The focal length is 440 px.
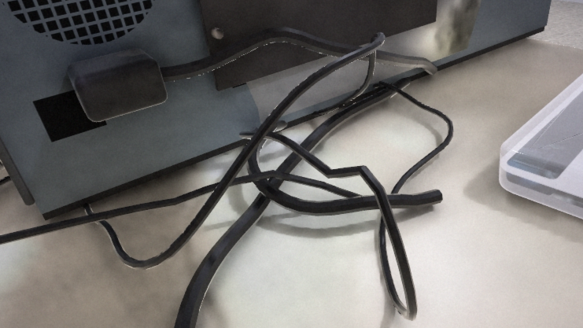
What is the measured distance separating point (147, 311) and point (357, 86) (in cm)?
20.1

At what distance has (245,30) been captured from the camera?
24.1 cm

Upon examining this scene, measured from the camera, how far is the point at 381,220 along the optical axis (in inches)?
7.74

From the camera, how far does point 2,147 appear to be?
0.205 m

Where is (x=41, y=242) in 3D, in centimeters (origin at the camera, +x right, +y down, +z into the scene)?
(-12.6, 4.0, 21.9)

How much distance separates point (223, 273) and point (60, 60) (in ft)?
0.411

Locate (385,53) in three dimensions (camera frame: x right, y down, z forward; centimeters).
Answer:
(5.4, -6.4, 25.1)

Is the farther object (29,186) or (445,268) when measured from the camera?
(29,186)

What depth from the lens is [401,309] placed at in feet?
0.479

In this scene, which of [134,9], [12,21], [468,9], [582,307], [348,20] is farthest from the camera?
[468,9]

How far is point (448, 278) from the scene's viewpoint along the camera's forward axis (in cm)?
17.0

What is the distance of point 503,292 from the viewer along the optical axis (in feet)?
0.530

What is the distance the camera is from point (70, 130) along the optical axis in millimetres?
219

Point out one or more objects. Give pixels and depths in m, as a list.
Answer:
- cord [321, 210]: 0.193 m
- long black cable [251, 217]: 0.205 m

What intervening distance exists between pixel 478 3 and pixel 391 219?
0.915 feet

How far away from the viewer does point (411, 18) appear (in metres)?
0.300

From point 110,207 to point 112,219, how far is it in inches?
0.49

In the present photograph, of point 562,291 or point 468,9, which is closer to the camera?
point 562,291
